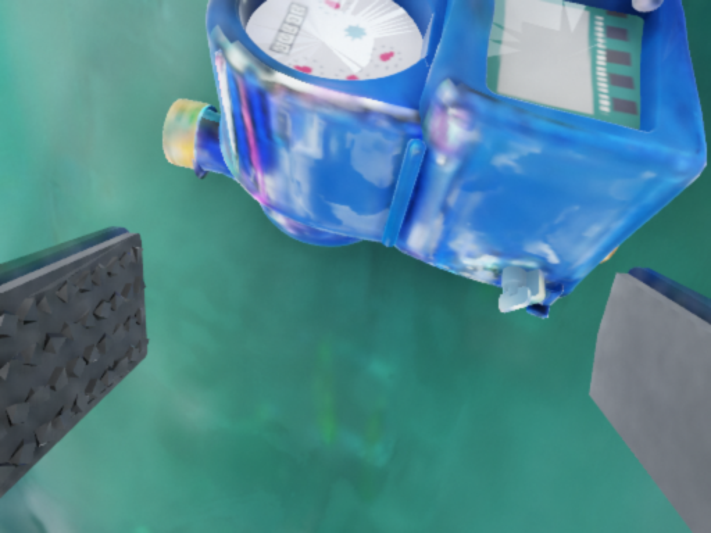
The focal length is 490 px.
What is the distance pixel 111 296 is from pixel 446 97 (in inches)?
3.49

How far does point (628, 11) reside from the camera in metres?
0.153

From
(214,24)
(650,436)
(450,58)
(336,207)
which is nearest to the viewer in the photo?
(650,436)

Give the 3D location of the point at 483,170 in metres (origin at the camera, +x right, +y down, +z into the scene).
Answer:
(0.035, -0.026, 0.134)

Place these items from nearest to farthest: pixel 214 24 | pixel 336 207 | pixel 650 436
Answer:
pixel 650 436
pixel 214 24
pixel 336 207

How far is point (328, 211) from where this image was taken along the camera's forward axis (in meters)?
0.173

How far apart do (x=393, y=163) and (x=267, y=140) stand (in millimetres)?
41

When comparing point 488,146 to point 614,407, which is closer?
point 614,407

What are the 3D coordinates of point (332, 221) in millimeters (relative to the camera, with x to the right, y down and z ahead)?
(-8, -16, 177)

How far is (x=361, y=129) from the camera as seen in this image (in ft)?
0.456

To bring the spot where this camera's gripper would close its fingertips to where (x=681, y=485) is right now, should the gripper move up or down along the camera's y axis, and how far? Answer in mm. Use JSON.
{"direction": "down", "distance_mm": 19}

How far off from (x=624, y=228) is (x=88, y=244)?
0.134m

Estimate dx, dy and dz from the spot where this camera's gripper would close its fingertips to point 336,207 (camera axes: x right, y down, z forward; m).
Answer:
(-0.009, -0.029, 0.078)

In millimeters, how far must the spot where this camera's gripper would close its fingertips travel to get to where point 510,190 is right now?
68

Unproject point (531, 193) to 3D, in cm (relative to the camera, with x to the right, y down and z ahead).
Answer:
(4.8, -2.0, 13.6)

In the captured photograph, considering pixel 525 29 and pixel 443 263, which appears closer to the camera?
pixel 525 29

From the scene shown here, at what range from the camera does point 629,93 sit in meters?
0.136

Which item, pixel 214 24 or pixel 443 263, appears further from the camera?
pixel 443 263

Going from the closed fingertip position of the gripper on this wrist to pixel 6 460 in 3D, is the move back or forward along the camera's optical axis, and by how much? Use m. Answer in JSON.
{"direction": "back", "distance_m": 0.031}

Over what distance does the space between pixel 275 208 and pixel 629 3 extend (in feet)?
0.432

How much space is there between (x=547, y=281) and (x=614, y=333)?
86 millimetres

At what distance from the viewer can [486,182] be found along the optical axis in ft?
0.453

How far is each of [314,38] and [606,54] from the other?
0.091m

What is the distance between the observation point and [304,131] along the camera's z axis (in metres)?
0.144

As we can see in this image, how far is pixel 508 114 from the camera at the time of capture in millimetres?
119

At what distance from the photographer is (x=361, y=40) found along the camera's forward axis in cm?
16.6

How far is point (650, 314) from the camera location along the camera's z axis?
7.4 centimetres
